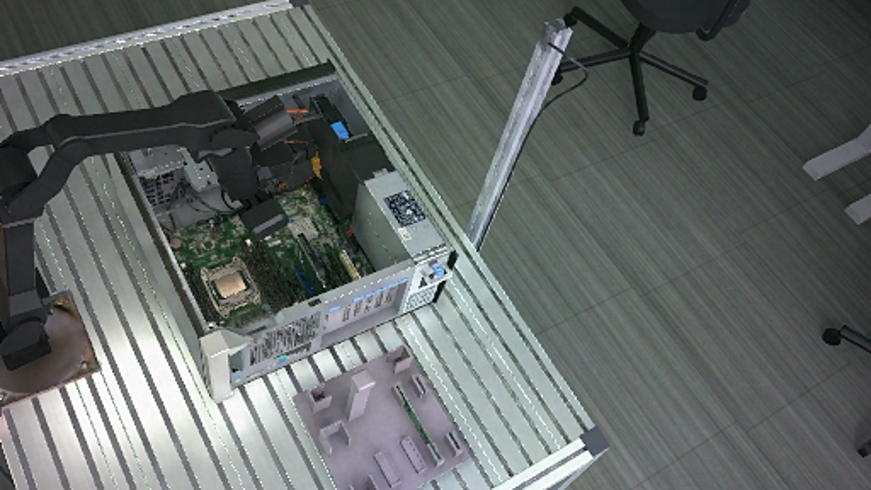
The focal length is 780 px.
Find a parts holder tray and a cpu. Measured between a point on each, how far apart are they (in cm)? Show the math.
Parts holder tray: at (366, 456), depth: about 119.9 cm
Cpu: at (232, 288), depth: about 128.9 cm
Difference across the image: about 34.5 cm
Depth difference = 128.9 - 119.9 = 9.0 cm
Distance = sqrt(difference across the image^2 + depth difference^2) = sqrt(34.5^2 + 9.0^2) = 35.7 cm
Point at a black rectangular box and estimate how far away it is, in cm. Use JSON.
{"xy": [332, 121], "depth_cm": 136.1}
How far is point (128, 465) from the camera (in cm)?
113.2
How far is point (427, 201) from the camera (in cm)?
150.3
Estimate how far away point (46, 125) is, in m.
0.914
